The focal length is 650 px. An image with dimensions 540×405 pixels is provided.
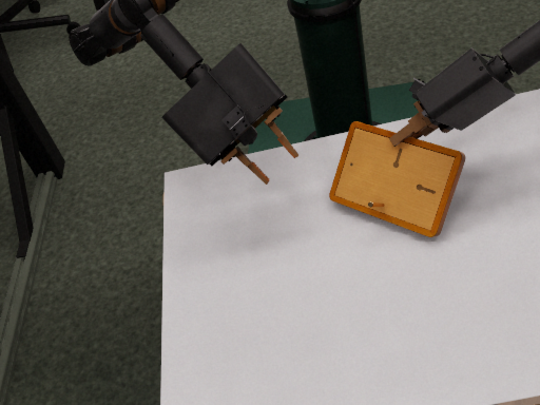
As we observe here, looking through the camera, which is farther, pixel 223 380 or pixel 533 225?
pixel 533 225

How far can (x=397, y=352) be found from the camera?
0.783 meters

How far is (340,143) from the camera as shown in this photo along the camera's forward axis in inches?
41.58

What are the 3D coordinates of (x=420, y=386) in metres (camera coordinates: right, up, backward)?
(0.173, -0.212, -0.748)

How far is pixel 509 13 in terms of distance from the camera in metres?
2.229

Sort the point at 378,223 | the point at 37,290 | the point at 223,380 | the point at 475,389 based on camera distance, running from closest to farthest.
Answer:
the point at 475,389 → the point at 223,380 → the point at 378,223 → the point at 37,290

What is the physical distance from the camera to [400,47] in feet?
7.276

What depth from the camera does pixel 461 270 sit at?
2.770 feet

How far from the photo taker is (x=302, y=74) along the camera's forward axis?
2227 millimetres

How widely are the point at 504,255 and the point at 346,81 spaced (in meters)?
0.595

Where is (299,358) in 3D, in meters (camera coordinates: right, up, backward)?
(0.036, -0.193, -0.804)

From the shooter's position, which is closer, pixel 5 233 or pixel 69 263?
pixel 69 263

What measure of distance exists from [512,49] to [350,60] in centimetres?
51.5

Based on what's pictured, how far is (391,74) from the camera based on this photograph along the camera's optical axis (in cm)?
212.8

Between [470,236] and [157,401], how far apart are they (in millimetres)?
899

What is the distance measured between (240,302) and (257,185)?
0.727ft

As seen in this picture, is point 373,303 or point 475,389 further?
point 373,303

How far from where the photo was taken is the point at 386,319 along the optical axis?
817 mm

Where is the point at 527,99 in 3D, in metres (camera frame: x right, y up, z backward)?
(0.413, 0.165, -1.039)

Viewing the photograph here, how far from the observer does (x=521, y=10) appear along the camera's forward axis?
222.8 centimetres

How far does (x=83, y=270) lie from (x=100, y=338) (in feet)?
0.805

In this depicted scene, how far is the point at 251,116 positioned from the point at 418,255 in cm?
29.1

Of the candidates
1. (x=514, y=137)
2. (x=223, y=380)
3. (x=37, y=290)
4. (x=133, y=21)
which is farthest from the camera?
(x=37, y=290)
